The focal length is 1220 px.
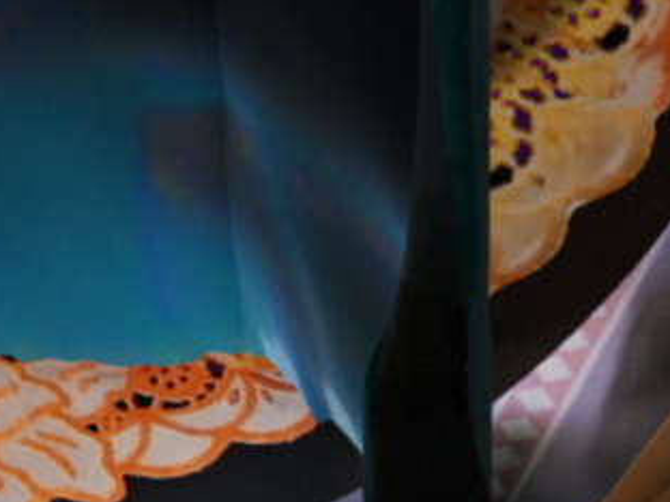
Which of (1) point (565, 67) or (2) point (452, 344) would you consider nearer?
(2) point (452, 344)

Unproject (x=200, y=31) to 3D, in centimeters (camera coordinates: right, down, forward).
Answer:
(-2.4, -3.9, 22.0)

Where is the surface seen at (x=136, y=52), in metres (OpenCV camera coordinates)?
(-0.035, -0.036, 0.223)

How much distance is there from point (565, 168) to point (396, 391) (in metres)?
0.155

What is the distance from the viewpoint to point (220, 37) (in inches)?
8.66

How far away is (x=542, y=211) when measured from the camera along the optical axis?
24.3 centimetres

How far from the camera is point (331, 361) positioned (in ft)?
0.734

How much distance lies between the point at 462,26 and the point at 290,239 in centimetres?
13.5

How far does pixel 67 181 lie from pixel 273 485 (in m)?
0.089

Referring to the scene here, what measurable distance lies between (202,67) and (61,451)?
0.103 metres

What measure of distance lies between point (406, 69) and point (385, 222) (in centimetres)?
2.9

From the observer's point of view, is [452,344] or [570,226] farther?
[570,226]

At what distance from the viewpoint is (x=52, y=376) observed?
0.887 ft

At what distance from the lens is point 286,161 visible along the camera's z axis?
211 mm

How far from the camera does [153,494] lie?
287mm

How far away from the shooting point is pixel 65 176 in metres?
0.238

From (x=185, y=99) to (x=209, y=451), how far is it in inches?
3.47

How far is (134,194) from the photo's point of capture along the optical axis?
239 millimetres

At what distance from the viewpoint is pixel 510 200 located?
24.2 cm

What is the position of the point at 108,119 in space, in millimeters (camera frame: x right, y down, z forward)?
(-41, -24, 230)
